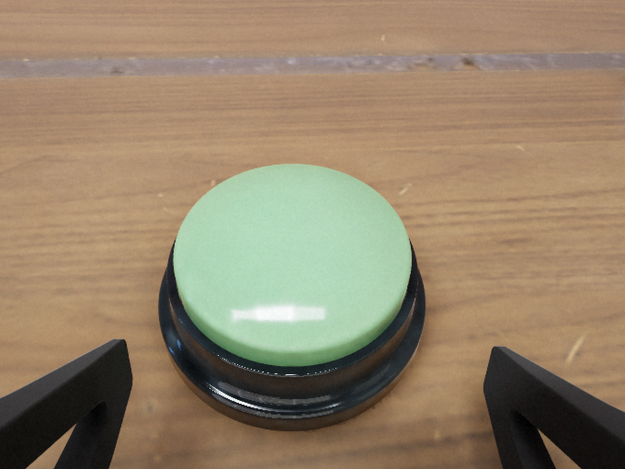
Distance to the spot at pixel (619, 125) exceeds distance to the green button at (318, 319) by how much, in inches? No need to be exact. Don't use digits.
five inches
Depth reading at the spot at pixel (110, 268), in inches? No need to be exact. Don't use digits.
seven inches
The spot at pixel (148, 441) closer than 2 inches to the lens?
no
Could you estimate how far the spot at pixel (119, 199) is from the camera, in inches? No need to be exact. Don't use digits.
eight inches
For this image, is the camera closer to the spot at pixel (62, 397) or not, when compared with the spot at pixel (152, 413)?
yes
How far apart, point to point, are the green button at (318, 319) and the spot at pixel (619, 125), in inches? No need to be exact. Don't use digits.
eight inches
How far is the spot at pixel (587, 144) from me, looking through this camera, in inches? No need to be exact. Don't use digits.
nine inches
